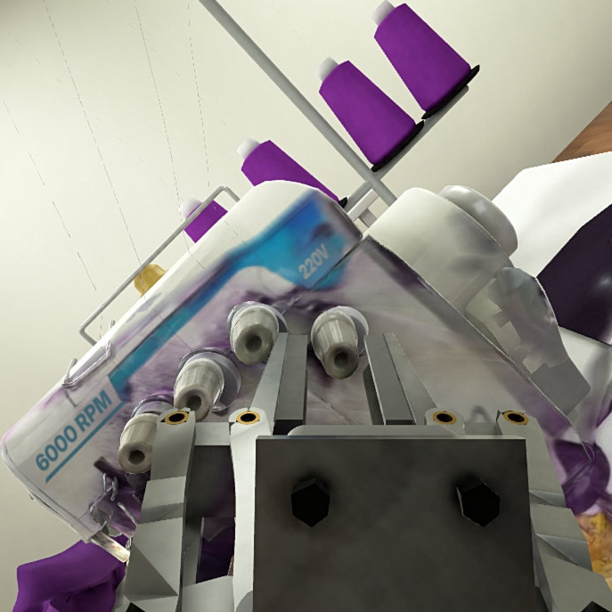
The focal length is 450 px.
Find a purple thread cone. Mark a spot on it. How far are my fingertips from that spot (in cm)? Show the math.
Where the fingertips would meet: pixel (335, 357), depth ≈ 18.6 cm
Purple thread cone: pixel (342, 83), depth ≈ 49.7 cm
Ahead = object depth − fingertip depth = 49.7 − 18.6 = 31.1 cm
Right of the fingertips ≈ 2.0 cm
Down from the fingertips ≈ -25.1 cm
Straight-line distance = √(ahead² + right² + down²) = √(31.1² + 2.0² + (-25.1)²) = 40.0 cm
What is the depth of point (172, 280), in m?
0.235
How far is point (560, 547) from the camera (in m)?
0.079
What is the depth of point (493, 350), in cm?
23.4
